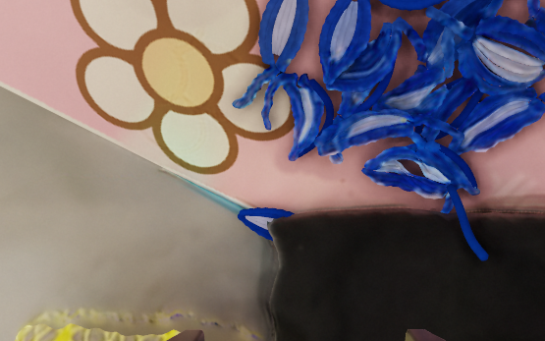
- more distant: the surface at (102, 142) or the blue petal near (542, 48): surface at (102, 142)
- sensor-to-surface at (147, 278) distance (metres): 0.458
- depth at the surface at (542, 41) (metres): 0.312
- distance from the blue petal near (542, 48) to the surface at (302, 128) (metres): 0.166
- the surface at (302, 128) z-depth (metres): 0.411
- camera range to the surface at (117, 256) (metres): 0.456
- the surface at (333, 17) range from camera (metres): 0.342
